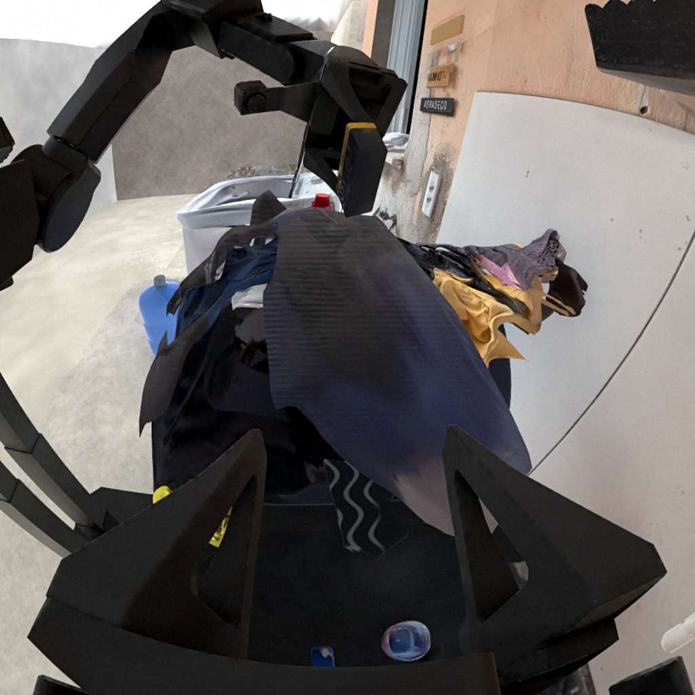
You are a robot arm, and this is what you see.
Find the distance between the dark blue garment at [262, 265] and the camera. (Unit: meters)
0.422 meters

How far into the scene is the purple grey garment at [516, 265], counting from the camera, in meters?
0.362 meters

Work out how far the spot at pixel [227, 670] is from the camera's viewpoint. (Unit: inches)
1.1 inches

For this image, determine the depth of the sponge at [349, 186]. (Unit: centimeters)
22.2 centimeters

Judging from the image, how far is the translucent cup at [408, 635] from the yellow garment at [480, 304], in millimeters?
524 millimeters

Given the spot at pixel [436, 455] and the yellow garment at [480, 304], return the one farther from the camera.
the yellow garment at [480, 304]

